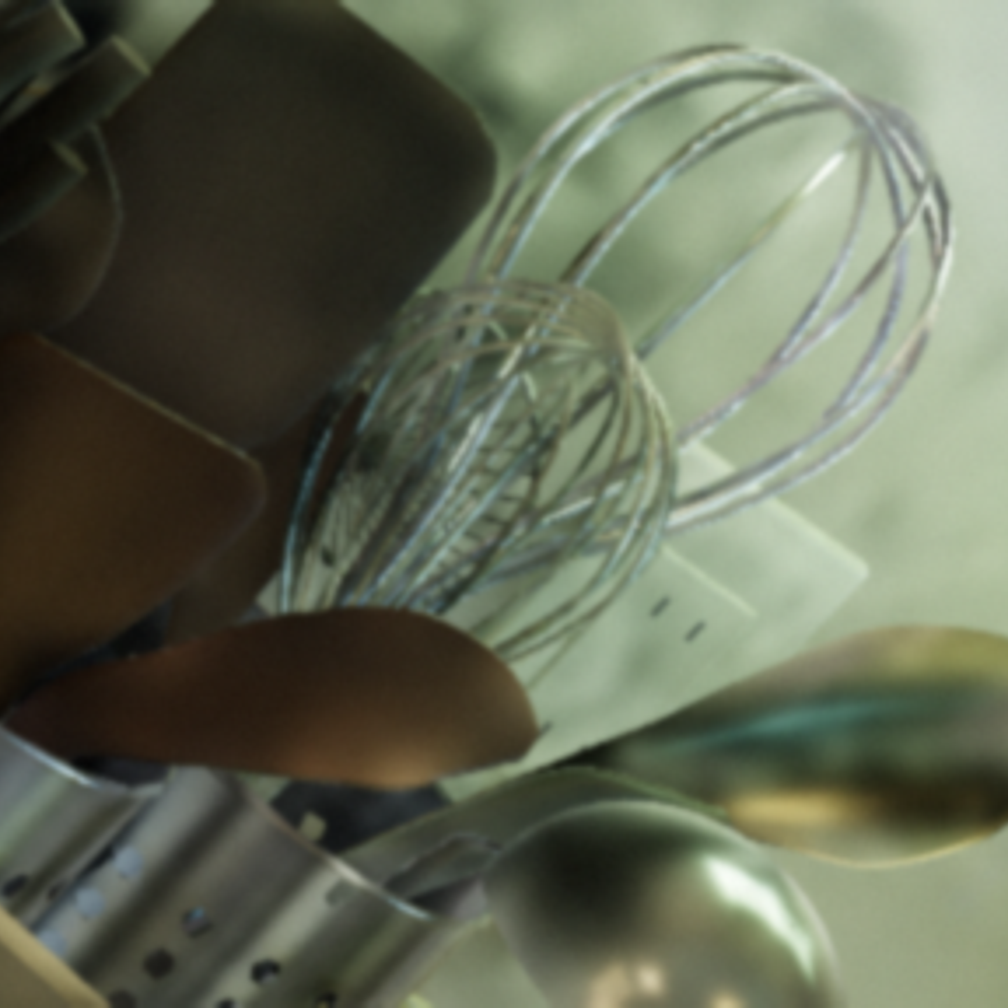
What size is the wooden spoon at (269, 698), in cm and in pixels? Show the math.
True size ≈ 9.9 cm
Opposite edges: (28, 698), (528, 698)
Size in the image = 528 - 28 = 500 px
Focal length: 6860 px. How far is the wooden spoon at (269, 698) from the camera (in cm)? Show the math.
Distance from the camera = focal length · true size / size in the image = 6860 · 9.9 / 500 = 135.8 cm
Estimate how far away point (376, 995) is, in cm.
140.8
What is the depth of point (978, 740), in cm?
146.9
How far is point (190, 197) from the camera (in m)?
1.353
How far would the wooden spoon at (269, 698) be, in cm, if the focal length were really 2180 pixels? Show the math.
Distance from the camera = focal length · true size / size in the image = 2180 · 9.9 / 500 = 43.2 cm
